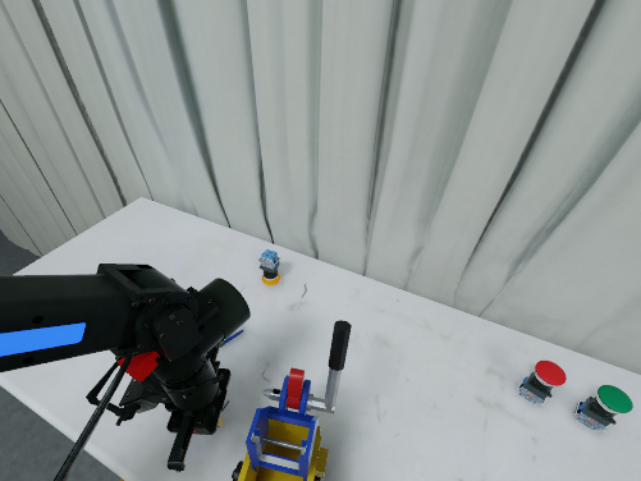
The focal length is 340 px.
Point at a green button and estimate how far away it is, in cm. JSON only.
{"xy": [598, 420], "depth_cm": 50.7}
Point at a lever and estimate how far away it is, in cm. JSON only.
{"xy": [346, 326], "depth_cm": 36.0}
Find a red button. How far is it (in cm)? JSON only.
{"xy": [535, 390], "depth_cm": 53.5}
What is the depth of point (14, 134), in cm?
116.5
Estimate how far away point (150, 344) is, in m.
0.301
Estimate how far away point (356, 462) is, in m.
0.490
